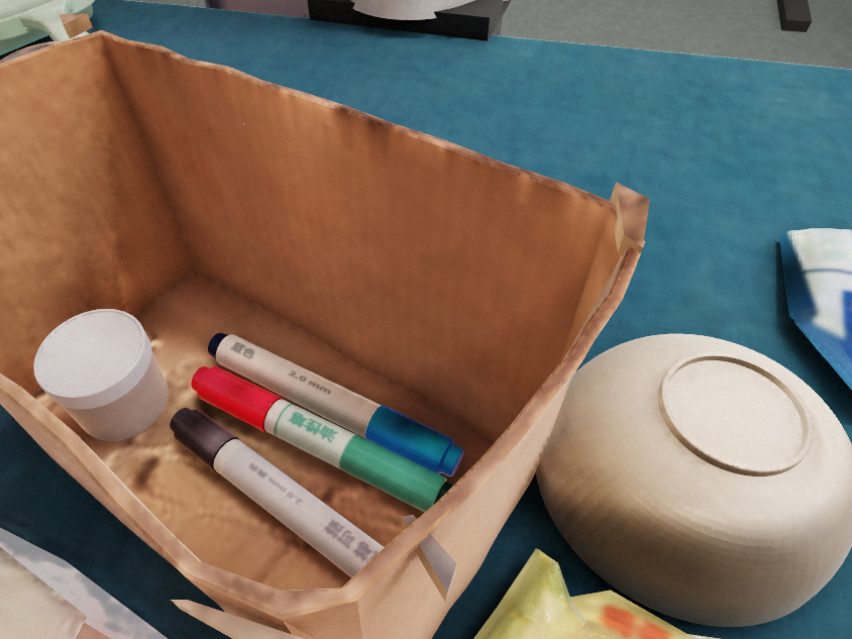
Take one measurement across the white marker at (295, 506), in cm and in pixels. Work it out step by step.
Real size ≈ 1.7 cm
Edge pixels: (283, 523), (307, 491)
Size in pixels = √((307 − 283)² + (523 − 491)²) = 40 px
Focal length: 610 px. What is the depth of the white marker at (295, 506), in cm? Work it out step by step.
Distance = focal length × real size ÷ size in pixels = 610 × 1.7 ÷ 40 = 25.9 cm
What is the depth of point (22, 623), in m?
0.24
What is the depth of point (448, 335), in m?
0.24
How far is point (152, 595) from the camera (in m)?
0.25
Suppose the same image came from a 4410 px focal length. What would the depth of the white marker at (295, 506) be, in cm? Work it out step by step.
Distance = focal length × real size ÷ size in pixels = 4410 × 1.7 ÷ 40 = 187.4 cm
